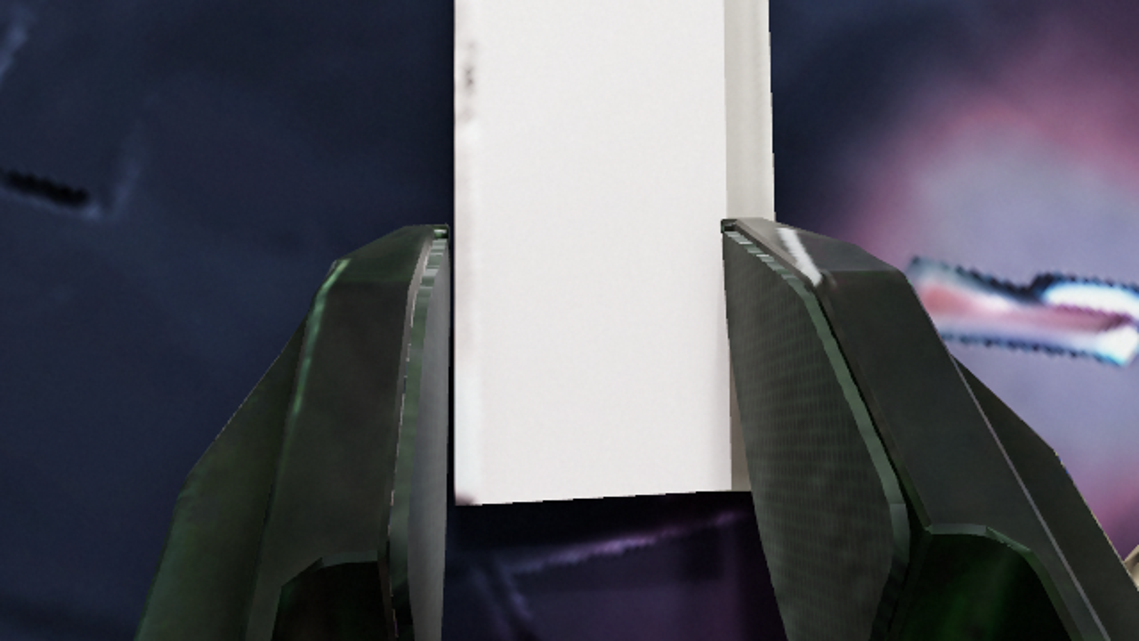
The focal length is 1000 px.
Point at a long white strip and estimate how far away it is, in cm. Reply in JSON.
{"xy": [609, 399], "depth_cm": 10.1}
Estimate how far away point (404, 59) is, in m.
0.119
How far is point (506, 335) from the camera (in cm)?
10.1
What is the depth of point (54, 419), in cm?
11.2
